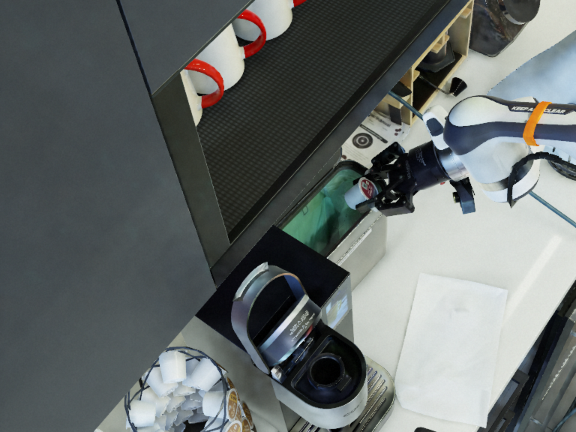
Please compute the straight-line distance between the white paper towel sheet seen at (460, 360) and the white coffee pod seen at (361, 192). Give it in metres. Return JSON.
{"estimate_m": 0.38}
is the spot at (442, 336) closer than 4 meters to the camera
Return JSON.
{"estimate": true}
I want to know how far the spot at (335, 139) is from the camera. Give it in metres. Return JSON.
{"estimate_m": 1.06}
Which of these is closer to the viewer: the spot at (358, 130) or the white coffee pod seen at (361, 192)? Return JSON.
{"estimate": "white coffee pod seen at (361, 192)"}
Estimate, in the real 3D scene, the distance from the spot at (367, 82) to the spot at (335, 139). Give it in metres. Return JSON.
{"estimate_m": 0.09}
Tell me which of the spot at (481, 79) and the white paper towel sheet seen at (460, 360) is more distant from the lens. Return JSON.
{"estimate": "spot at (481, 79)"}
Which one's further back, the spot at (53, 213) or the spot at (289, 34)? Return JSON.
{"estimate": "spot at (289, 34)"}
